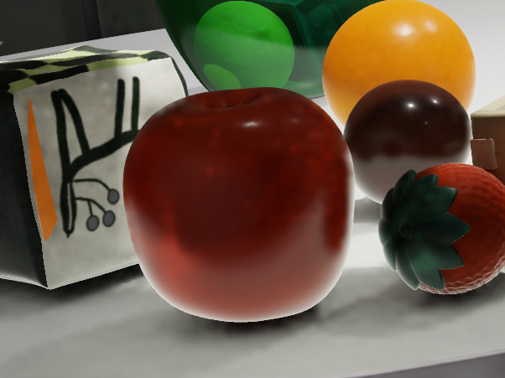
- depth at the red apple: 532 millimetres
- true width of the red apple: 73 millimetres
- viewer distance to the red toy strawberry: 547 millimetres
